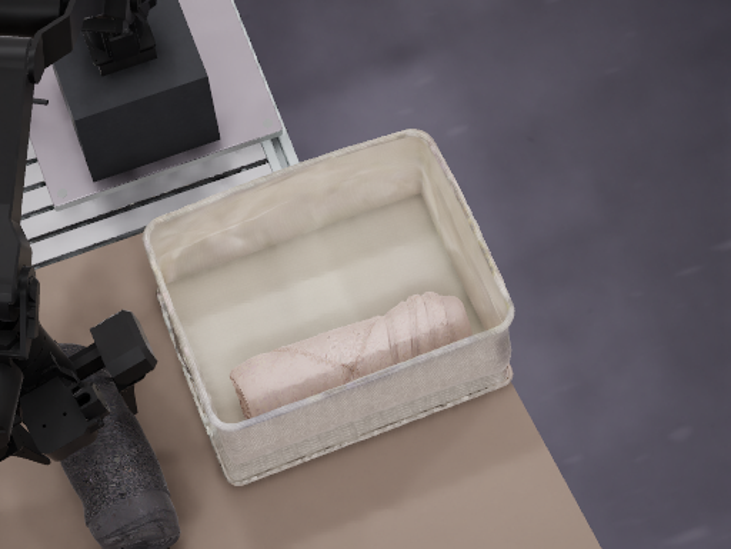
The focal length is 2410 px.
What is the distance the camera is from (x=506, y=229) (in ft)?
10.869

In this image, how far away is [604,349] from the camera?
3.228m

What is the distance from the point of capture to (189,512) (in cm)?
219.5

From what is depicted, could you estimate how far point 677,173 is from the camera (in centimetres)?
333.9

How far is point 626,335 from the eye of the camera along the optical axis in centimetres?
323.5

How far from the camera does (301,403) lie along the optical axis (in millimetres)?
2084

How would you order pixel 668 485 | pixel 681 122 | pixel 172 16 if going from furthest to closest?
pixel 681 122 > pixel 668 485 > pixel 172 16

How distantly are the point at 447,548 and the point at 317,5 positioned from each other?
57.84 inches

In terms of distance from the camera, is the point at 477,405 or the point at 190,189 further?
the point at 190,189

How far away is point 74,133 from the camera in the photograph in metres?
2.528

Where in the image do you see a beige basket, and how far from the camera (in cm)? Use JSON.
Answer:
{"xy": [277, 269], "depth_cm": 227.9}

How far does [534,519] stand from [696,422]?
103.9 cm

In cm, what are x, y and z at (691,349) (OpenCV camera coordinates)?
(43.7, 10.0, 322.2)

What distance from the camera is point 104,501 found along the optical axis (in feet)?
6.981

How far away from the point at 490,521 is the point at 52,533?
0.399m

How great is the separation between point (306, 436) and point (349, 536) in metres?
0.100

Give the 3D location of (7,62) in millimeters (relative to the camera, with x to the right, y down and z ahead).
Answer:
(-291, -172, 1957)

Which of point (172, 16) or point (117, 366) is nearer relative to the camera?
point (117, 366)
